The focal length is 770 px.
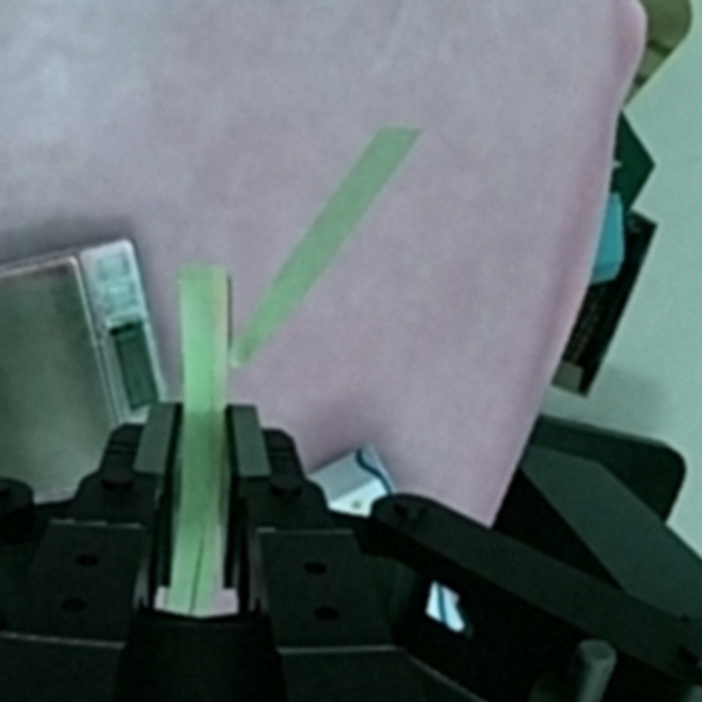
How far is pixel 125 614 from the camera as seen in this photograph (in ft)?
0.234

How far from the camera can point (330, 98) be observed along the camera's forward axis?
0.313 m

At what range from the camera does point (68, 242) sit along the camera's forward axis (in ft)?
1.015

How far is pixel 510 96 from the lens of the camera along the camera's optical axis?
32.6 cm

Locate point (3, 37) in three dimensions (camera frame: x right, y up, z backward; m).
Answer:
(-0.144, 0.135, -0.281)

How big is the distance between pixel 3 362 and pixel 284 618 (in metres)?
0.265

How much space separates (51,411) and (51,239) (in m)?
0.075

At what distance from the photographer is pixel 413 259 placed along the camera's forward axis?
1.108 ft

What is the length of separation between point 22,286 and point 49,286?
12 millimetres

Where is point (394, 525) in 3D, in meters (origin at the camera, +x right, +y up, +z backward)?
(0.007, -0.025, -0.107)

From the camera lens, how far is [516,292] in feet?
1.150

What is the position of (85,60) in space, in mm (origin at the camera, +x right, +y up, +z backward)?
(-108, 123, -291)

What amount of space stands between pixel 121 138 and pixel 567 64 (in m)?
0.204

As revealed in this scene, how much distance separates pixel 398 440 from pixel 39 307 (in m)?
0.174

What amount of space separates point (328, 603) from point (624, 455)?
109.5cm

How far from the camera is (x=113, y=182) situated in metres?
0.306

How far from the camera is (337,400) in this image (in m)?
0.349

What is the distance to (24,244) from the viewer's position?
1.005ft
